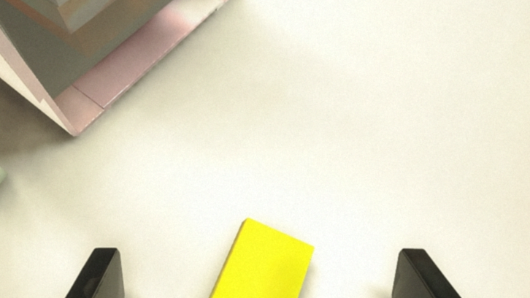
The gripper needs to line up with the point at (323, 74); what side-to-side move does that take? (Unit: cm)
right 3 cm
if the hand moves 4 cm straight ahead, does it still fall short of the point at (500, 56)
Yes or no?
yes
How far past the fingertips, in the pointing direction, is the point at (323, 74)? (Unit: cm)
around 7 cm
Tell me the along-axis distance from the gripper's tips to the point at (106, 194). (Unit: cm)
around 2 cm
